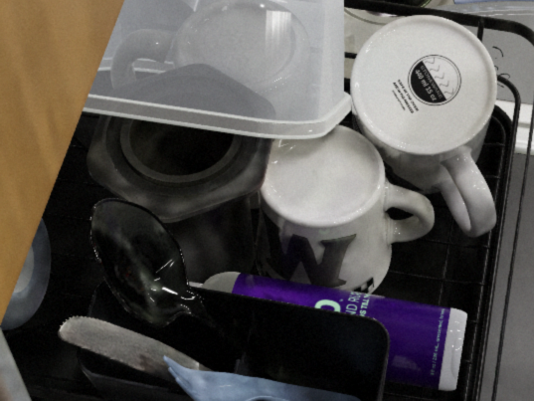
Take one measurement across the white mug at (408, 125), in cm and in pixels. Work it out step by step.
Real size ≈ 8.3 cm
Opposite edges: (353, 125), (488, 126)
Size in the image = sqrt((488 - 353)^2 + (126 - 125)^2) = 135 px
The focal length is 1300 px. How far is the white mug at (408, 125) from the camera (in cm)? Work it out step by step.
Distance from the camera = focal length * real size / size in the image = 1300 * 8.3 / 135 = 79.9 cm
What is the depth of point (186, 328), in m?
0.720
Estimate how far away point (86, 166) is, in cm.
89.0
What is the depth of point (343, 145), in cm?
76.2
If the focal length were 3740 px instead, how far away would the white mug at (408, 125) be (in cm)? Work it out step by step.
Distance from the camera = focal length * real size / size in the image = 3740 * 8.3 / 135 = 229.9 cm
